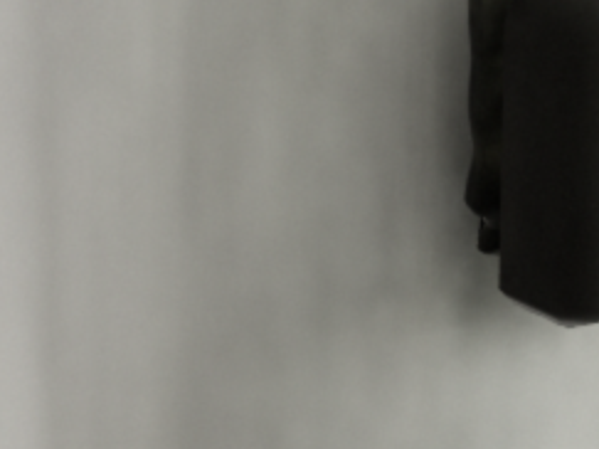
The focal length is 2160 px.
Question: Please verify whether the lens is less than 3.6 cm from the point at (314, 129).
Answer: No

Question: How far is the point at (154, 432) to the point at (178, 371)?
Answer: 0.4 cm

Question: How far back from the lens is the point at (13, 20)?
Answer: 8.5 cm

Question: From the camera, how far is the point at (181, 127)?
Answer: 8.3 cm

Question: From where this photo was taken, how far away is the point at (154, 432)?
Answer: 9.1 cm

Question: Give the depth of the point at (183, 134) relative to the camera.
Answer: 8.3 cm

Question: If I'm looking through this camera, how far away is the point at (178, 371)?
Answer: 8.9 cm

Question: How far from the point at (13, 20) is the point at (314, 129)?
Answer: 1.3 cm

